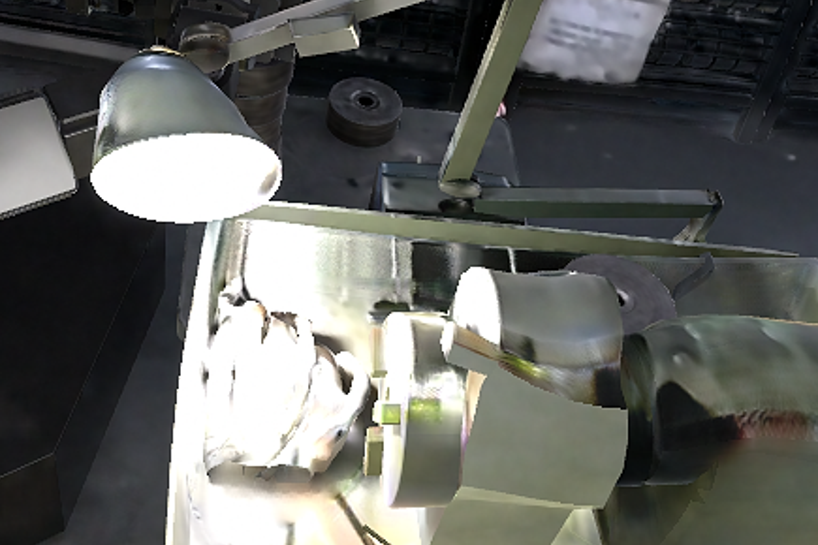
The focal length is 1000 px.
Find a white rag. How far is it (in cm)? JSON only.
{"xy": [262, 442], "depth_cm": 70.6}
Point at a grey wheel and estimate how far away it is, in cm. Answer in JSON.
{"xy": [377, 108], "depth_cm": 130.4}
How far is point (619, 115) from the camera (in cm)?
239.5
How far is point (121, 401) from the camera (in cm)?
164.5
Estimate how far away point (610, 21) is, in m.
2.167
